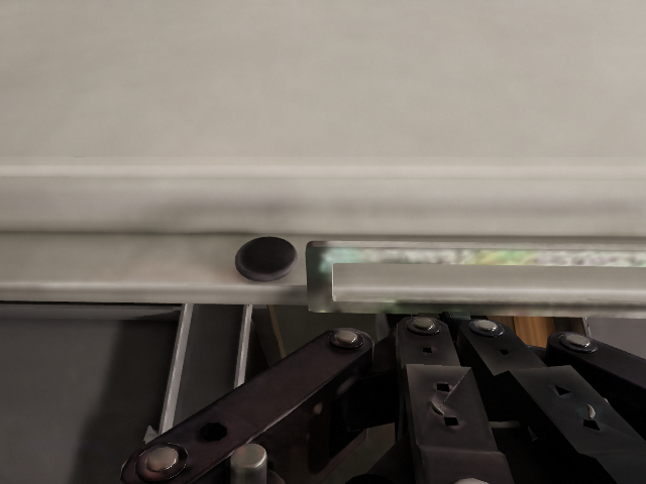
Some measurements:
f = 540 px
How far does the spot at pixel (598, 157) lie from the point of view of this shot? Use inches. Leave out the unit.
5.4
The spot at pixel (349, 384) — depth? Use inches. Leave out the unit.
4.3
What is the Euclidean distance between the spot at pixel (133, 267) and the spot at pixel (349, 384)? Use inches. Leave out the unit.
2.6
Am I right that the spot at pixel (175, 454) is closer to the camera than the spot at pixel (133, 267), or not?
yes
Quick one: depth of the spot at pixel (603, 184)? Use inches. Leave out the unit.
5.3
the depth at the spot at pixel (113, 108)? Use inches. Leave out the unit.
6.5
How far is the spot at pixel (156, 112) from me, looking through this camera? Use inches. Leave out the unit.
6.4
